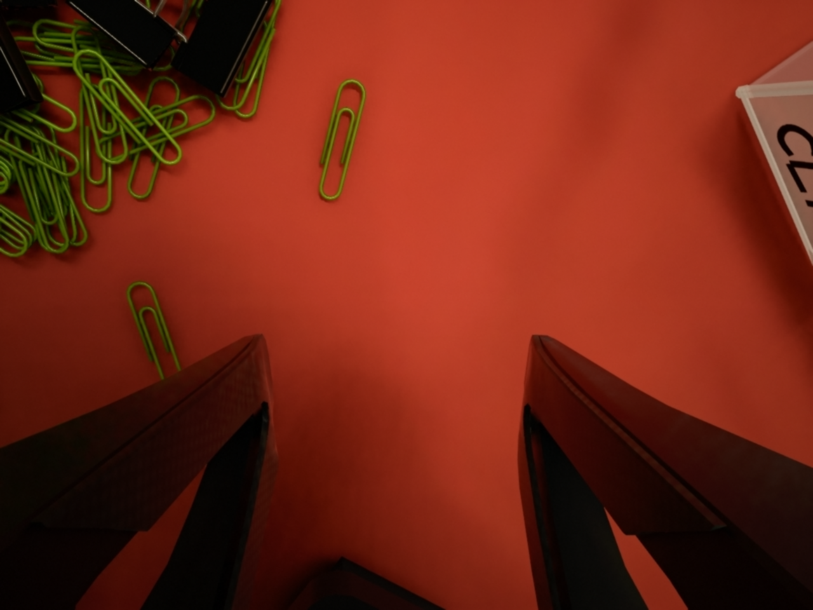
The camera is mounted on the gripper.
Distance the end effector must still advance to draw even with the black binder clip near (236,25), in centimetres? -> 6.9
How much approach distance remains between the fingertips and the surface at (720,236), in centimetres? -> 8.7
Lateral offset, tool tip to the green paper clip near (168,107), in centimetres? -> left by 5.6
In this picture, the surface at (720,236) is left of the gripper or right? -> right
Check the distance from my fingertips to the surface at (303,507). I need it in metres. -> 0.107
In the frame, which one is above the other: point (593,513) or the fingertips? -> the fingertips
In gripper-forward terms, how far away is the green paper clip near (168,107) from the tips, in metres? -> 0.070
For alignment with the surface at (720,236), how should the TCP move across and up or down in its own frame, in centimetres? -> right by 9.8 and down by 1.5
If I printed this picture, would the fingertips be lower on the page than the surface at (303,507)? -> no
